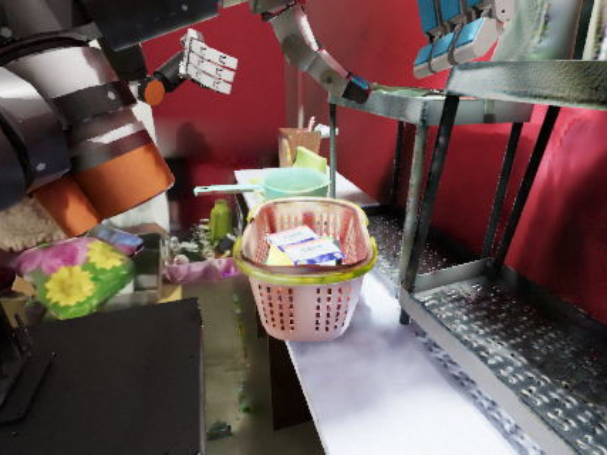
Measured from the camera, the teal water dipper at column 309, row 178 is 80.2 cm away.
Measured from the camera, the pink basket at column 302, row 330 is 46.5 cm away.
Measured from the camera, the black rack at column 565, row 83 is 25.2 cm away.
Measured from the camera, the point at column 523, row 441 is 34.5 cm away.
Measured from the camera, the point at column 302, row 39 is 31.9 cm away.
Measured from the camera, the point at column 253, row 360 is 135.7 cm away.
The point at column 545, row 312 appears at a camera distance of 47.3 cm.
